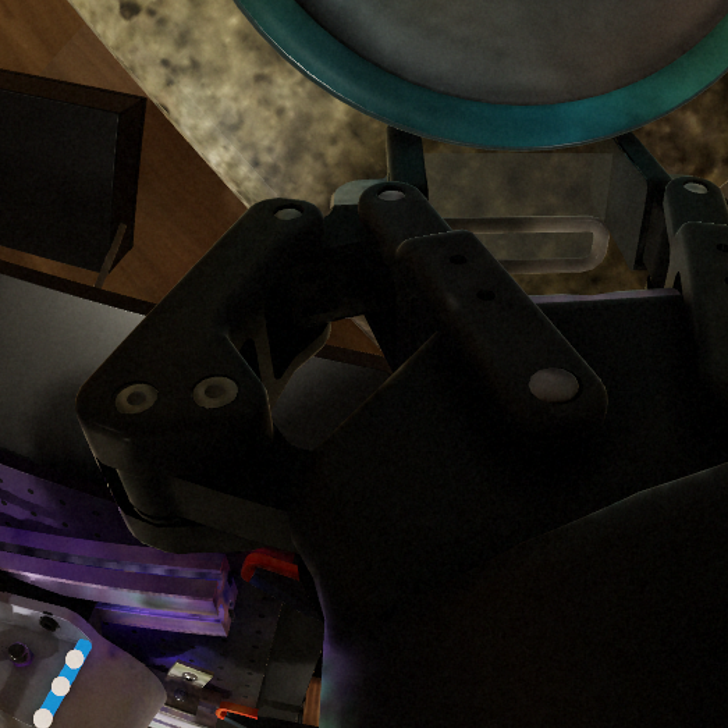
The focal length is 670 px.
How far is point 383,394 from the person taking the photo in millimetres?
82

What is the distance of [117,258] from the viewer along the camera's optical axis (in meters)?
0.992

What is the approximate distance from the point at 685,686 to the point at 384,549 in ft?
0.123

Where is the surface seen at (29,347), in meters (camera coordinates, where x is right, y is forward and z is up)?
(-0.206, 0.382, 0.001)

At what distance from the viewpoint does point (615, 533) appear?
0.039m

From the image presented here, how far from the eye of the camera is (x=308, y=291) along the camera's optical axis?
0.377 feet

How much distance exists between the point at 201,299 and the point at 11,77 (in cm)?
102.2

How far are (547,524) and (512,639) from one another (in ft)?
0.094

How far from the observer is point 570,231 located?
6.04 inches

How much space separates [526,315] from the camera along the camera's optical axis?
3.17 inches

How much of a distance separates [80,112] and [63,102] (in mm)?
30

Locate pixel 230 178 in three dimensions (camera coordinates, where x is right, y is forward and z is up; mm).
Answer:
(-42, 197, 56)

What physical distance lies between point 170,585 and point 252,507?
1.290ft

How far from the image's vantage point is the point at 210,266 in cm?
9.9

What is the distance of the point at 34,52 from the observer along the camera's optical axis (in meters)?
0.954

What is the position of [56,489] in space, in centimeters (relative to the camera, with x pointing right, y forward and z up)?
(-21.2, 43.4, -9.7)

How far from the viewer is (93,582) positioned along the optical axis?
42.7cm
